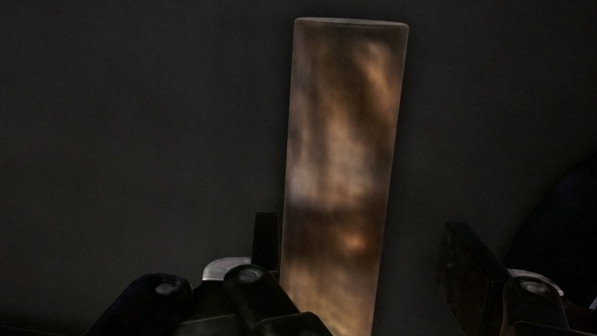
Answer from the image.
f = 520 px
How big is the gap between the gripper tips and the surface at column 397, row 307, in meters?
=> Measured at the fingertips, my distance to the surface at column 397, row 307 is 0.055 meters.
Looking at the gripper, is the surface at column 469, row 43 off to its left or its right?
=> With the gripper as reference, the surface at column 469, row 43 sits to the right.
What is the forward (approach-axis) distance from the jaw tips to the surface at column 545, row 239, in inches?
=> Measured along the approach axis, the fingertips are short of the surface at column 545, row 239 by 0.4 inches.
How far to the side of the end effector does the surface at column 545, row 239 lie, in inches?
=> The horizontal offset in the image from the tool tip to the surface at column 545, row 239 is 2.7 inches right.
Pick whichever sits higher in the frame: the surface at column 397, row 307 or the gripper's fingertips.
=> The gripper's fingertips are higher in the frame.
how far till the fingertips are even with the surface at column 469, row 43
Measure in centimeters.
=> The gripper's remaining advance to be level with the surface at column 469, row 43 is 2.6 centimeters.
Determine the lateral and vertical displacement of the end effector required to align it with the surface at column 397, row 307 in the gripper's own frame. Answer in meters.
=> The alignment correction needed for the surface at column 397, row 307 in gripper coordinates is 0.023 meters right and 0.043 meters down.
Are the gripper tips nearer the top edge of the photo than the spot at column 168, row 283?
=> Yes.
